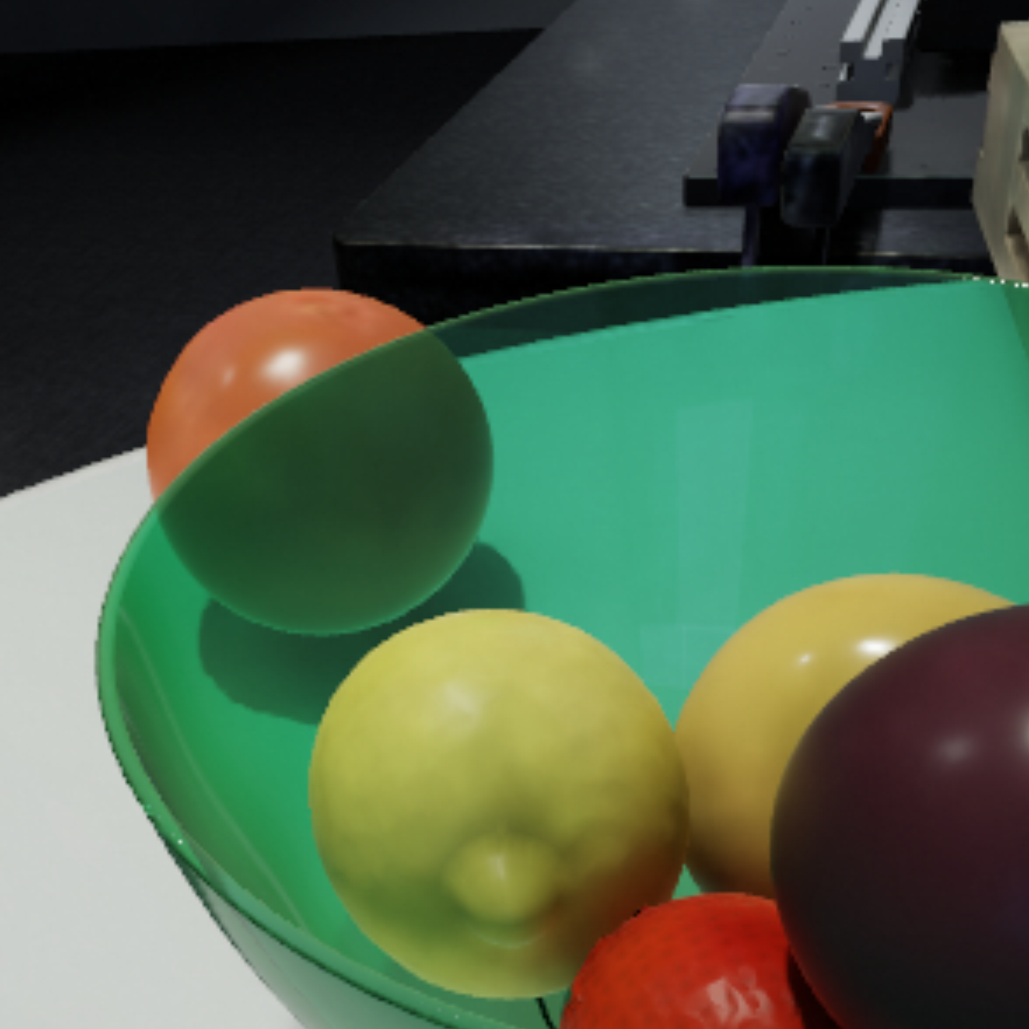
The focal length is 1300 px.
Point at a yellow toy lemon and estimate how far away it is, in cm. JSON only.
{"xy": [449, 810], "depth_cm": 15.9}
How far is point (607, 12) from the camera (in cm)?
79.1
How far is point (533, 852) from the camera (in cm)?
15.8
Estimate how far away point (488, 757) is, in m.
0.16
